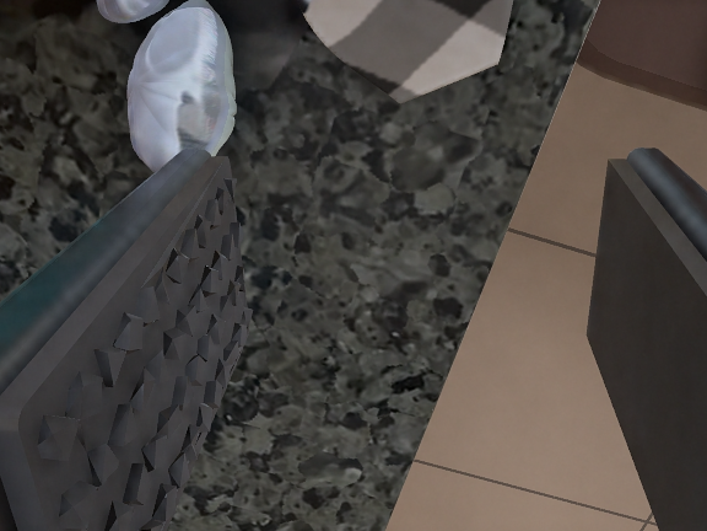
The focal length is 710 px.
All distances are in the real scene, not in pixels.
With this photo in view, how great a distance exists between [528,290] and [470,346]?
0.423 ft

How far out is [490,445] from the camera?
3.905 ft

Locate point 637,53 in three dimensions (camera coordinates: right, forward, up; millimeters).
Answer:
(184, 454, 138)

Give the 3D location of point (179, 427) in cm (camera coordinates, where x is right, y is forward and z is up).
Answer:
(-1.7, 7.0, -1.5)

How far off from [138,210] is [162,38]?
0.11 m

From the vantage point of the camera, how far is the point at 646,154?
0.259ft

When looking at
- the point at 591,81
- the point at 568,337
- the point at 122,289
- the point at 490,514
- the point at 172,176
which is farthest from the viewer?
the point at 490,514

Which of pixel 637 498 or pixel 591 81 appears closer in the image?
pixel 591 81

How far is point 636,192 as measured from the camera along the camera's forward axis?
0.235 ft

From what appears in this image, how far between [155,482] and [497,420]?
1.16m

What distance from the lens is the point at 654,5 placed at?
440 mm

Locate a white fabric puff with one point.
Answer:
(171, 112)

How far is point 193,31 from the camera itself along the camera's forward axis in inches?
6.58

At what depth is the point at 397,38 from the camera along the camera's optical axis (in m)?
0.17

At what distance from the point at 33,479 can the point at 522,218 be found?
100.2 centimetres

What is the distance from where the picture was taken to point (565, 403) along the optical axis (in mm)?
1140

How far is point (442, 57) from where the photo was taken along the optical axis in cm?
17.6

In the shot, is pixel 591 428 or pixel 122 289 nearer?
pixel 122 289
